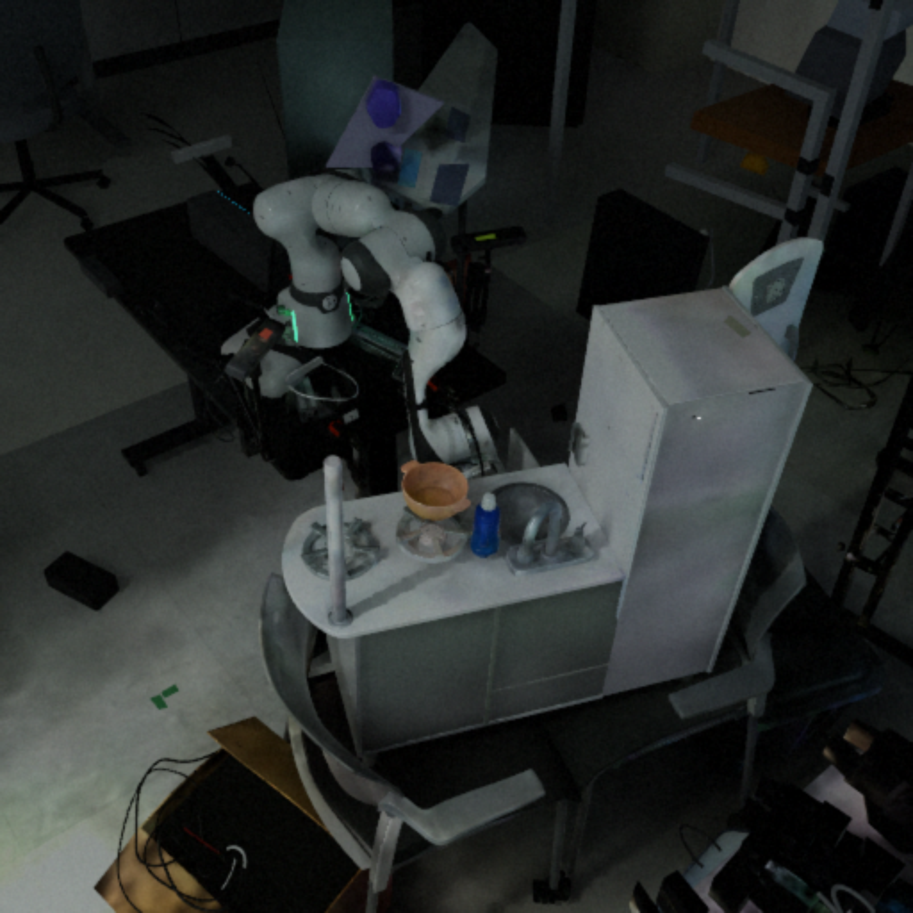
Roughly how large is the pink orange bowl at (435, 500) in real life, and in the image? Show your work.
Actual size ~ 12.1 cm
Opposite edges: (403, 490), (468, 490)
Size in the image = 468 - 403 = 65 px
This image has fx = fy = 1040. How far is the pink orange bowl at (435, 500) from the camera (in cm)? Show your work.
Distance from the camera = focal length * actual size / size in the image = 1040 * 12.1 / 65 = 193.6 cm
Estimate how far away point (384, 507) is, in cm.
194.1
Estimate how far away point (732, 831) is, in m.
2.28
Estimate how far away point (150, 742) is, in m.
2.56
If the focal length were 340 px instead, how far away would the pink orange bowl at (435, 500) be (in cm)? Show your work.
Distance from the camera = focal length * actual size / size in the image = 340 * 12.1 / 65 = 63.3 cm
